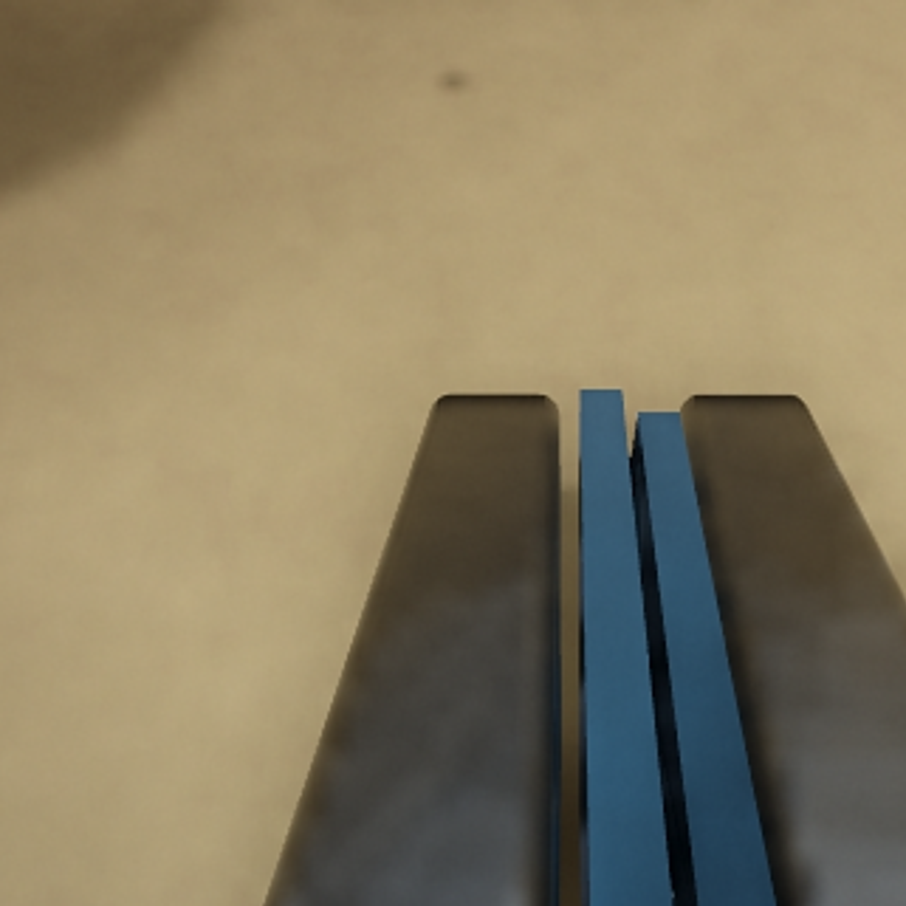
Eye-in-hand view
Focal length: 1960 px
[request] How far laterally do the gripper fingers have to travel to be aligned with pixel (60, 486)?
Options: right: 33mm | left: 33mm
[reply] left: 33mm
[request] how far in front of the tool tip is pixel (60, 486), along the approach
Options: 5mm | 51mm | 11mm | 24mm
[reply] 24mm
